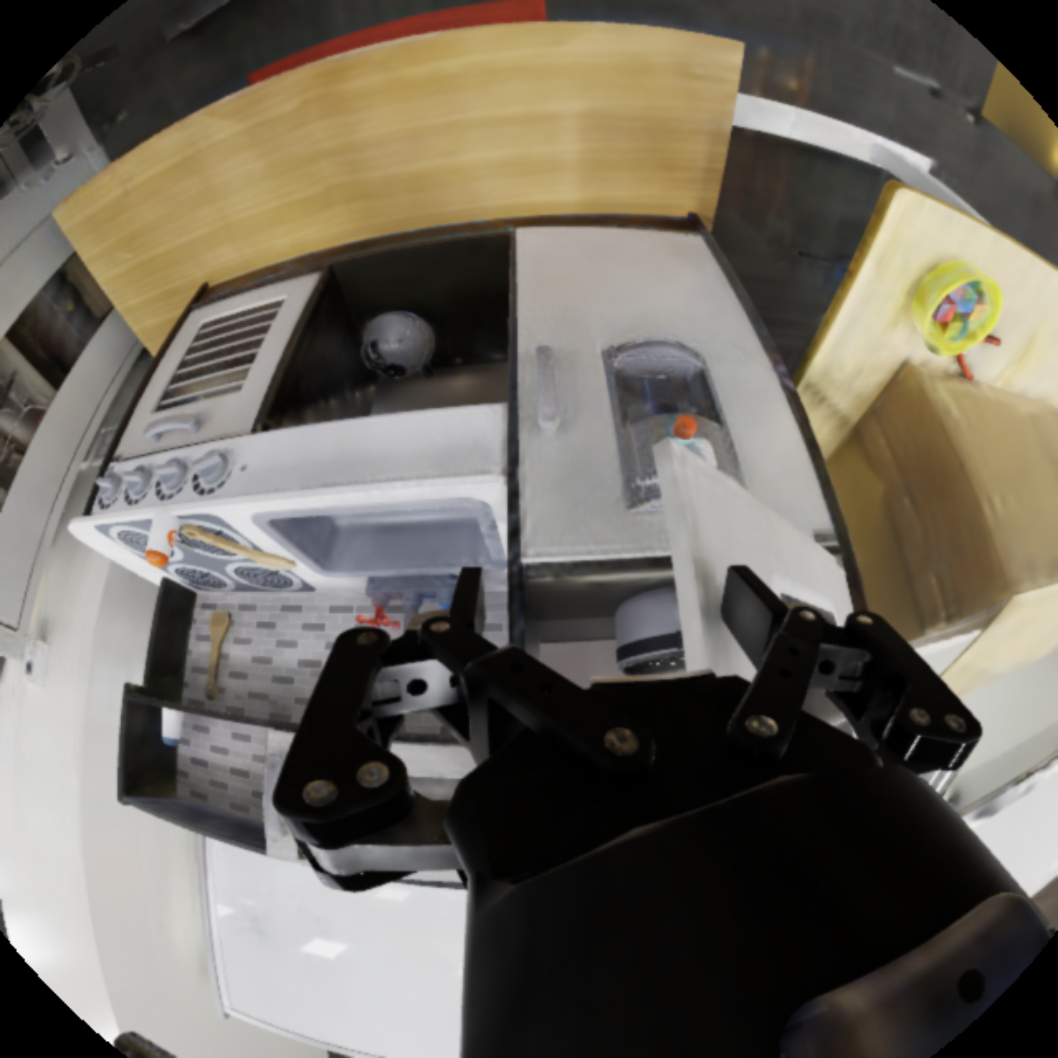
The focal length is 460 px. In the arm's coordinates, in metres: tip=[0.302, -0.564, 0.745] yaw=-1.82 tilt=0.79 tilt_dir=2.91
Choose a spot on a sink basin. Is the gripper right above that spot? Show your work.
Sink basin: at (399, 523)
Where the gripper would land: (537, 115)
Offset right in the image ≈ -0.186 m
Offset up in the image ≈ -0.352 m
Image right, in the arm's axes = (cos(yaw), sin(yaw)) = (cos(-1.82), sin(-1.82)) = (-0.247, -0.969)
Image up, in the arm's axes = (-sin(yaw), cos(yaw)) = (0.969, -0.247)
Move = offset right × image right + offset up × image up = -0.186 × (-0.247, -0.969) + (-0.352) × (0.969, -0.247) = (-0.295, 0.267) m
Target = tip + move = (0.302, -0.564) + (-0.295, 0.267) = (0.007, -0.297) m
Length of the move = √((-0.295)² + 0.267²) = 0.398 m
Lined up (within 0.02 m)? 0.398 ≥ 0.02, so no
